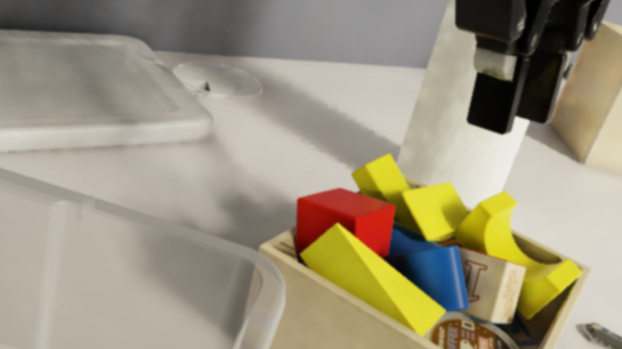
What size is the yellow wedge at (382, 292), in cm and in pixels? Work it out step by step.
True size ≈ 6.2 cm
Edge pixels: (316, 239), (428, 330)
Apparent size = √((428 − 316)² + (330 − 239)²) = 144 px
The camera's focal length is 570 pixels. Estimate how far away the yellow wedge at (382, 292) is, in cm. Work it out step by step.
Depth = focal length × true size / apparent size = 570 × 6.2 / 144 = 24.5 cm
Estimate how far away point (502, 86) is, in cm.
26.5
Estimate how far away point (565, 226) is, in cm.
50.9
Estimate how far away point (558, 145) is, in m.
0.704
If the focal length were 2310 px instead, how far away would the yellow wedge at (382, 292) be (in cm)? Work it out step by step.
Depth = focal length × true size / apparent size = 2310 × 6.2 / 144 = 99.5 cm
